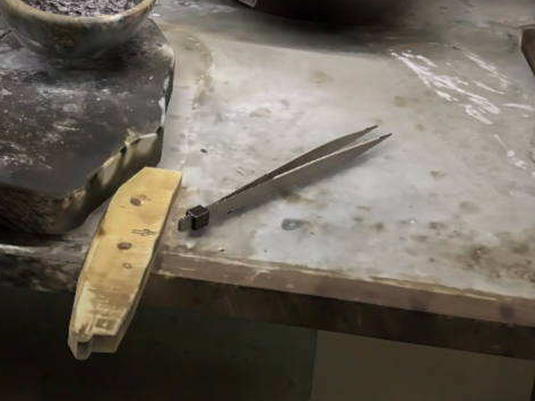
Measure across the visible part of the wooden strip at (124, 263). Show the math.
Physical size ≈ 3.7 cm
Opposite edges: (87, 250), (149, 272)
Apparent size = √((149 − 87)² + (272 − 250)²) = 66 px
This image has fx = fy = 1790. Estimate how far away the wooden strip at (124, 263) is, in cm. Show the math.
Distance = focal length × physical size ÷ apparent size = 1790 × 3.7 ÷ 66 = 100.3 cm
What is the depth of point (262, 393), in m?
1.070
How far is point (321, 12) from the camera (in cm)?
123.7
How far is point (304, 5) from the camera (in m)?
1.228
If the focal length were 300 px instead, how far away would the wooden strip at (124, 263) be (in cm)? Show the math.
Distance = focal length × physical size ÷ apparent size = 300 × 3.7 ÷ 66 = 16.8 cm
